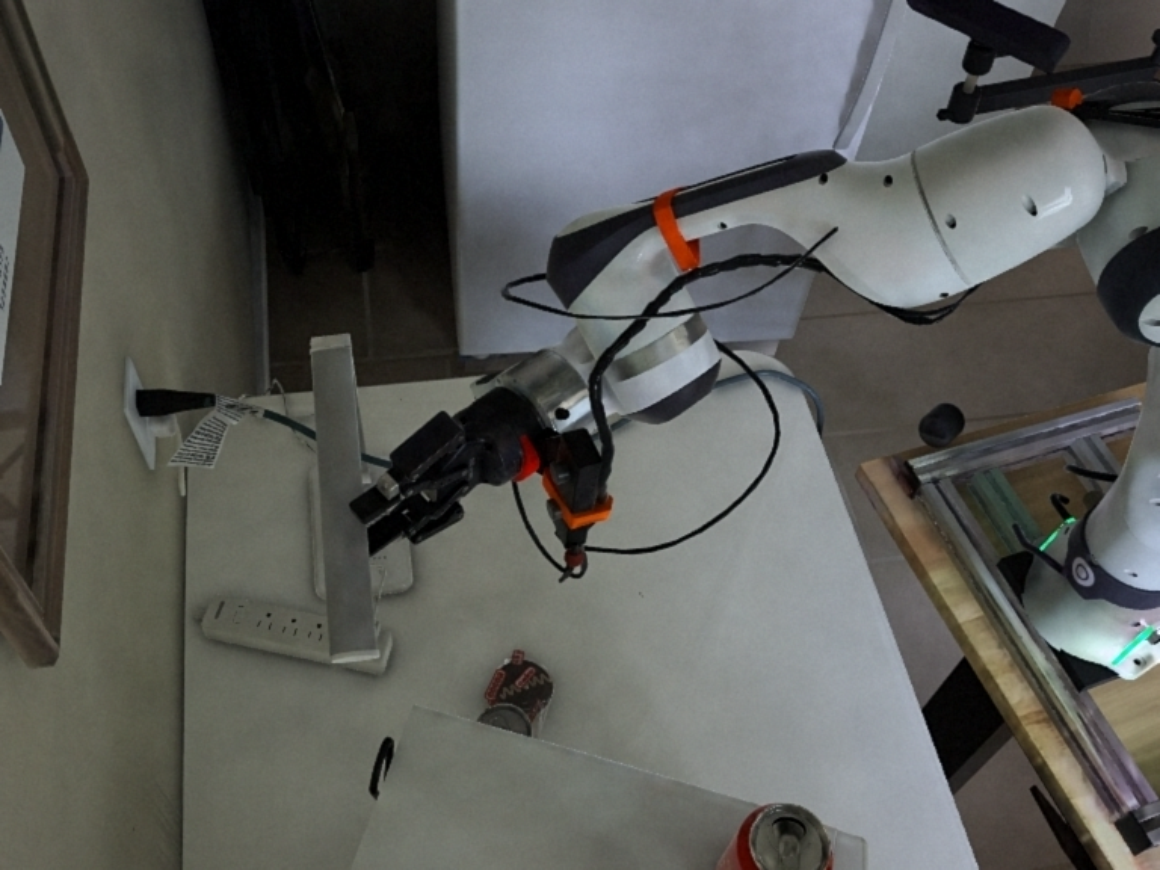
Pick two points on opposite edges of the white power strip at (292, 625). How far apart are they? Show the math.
Real size ≈ 4.7 cm
Edge pixels: (286, 653), (296, 610)
Apparent size = √((296 − 286)² + (653 − 610)²) = 44 px
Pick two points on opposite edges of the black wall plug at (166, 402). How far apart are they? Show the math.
Real size ≈ 7.8 cm
Edge pixels: (135, 402), (215, 402)
Apparent size = 215 − 135 = 80 px
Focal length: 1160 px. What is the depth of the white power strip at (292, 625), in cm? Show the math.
Depth = focal length × real size ÷ apparent size = 1160 × 4.7 ÷ 44 = 123.9 cm
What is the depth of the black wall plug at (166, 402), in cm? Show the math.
Depth = focal length × real size ÷ apparent size = 1160 × 7.8 ÷ 80 = 113.1 cm
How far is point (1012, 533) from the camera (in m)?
1.415
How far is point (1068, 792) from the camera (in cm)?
125.6
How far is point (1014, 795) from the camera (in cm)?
203.1
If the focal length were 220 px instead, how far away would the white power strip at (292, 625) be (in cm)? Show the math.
Depth = focal length × real size ÷ apparent size = 220 × 4.7 ÷ 44 = 23.5 cm
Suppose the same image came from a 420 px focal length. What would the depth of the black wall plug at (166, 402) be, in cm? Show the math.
Depth = focal length × real size ÷ apparent size = 420 × 7.8 ÷ 80 = 41.0 cm
